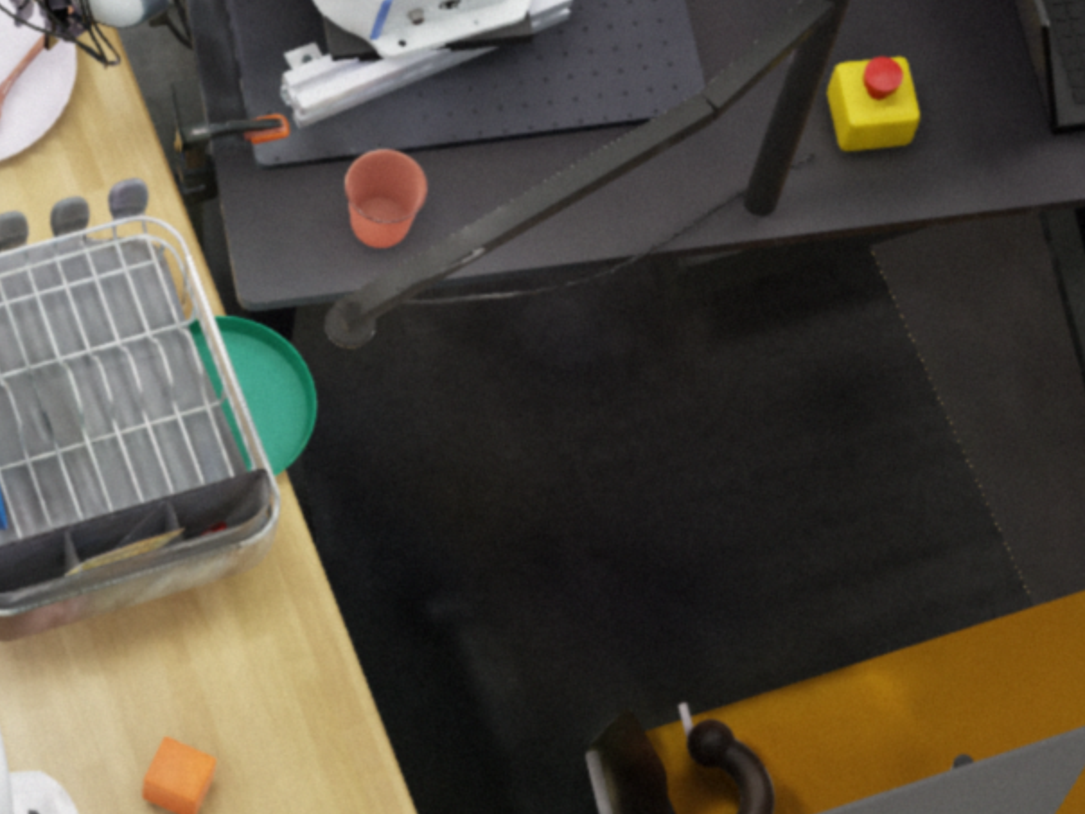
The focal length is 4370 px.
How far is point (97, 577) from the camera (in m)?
4.016
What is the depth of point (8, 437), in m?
4.183
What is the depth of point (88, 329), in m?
4.243
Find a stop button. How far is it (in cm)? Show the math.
Position in the image: (855, 92)
Edge pixels: (831, 109), (916, 97)
Span in the image = √((916 − 831)² + (109 − 97)²) = 86 px
Actual span ≈ 8.4 cm
Depth = focal length × actual span / span in the image = 4370 × 8.4 / 86 = 426.8 cm
